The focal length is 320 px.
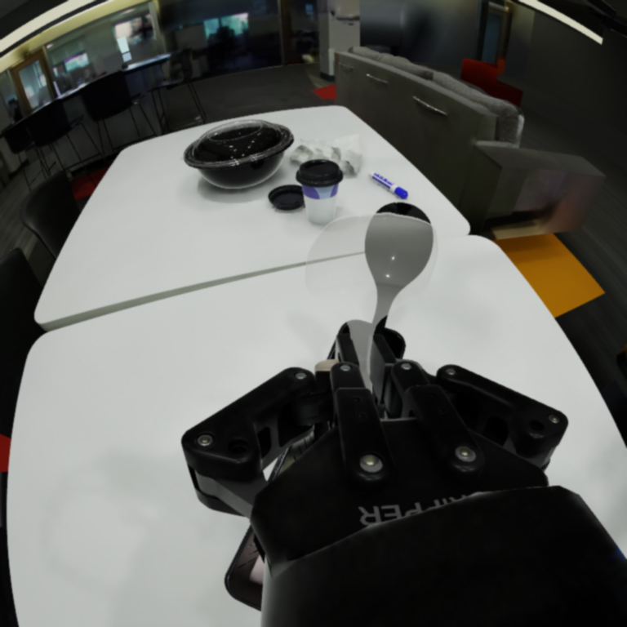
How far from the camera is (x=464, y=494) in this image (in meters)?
0.064

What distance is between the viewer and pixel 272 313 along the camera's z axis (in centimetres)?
45.0

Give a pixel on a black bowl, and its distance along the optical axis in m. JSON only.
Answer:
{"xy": [256, 175], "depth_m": 0.627}

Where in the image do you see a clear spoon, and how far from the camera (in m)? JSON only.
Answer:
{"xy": [376, 281], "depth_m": 0.152}

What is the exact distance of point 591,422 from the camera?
0.308m

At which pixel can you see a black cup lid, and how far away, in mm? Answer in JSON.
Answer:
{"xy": [287, 201], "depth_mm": 628}

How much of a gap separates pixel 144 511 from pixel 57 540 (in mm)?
157

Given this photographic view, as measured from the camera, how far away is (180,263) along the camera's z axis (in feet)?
1.733

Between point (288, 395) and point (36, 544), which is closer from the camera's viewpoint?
point (288, 395)

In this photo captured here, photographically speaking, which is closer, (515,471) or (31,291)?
(515,471)

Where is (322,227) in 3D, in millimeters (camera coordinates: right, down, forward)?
(17, -158, 569)

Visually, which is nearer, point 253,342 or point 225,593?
point 225,593

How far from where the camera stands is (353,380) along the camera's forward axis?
0.116 m

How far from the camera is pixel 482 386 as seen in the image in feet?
0.356

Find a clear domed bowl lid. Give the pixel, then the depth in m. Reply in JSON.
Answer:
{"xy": [255, 135], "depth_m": 0.584}

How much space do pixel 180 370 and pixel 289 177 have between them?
0.510 meters

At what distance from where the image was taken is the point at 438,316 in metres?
0.434

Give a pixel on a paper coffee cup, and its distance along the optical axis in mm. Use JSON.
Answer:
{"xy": [324, 214], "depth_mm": 550}

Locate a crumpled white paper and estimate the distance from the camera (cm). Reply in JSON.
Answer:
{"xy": [314, 150], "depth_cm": 69.3}

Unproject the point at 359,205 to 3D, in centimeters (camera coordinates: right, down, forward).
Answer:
(9.3, -21.8, 61.2)

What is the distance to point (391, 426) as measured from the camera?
9.4cm

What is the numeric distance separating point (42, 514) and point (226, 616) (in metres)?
0.288

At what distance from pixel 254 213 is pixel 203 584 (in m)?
0.612
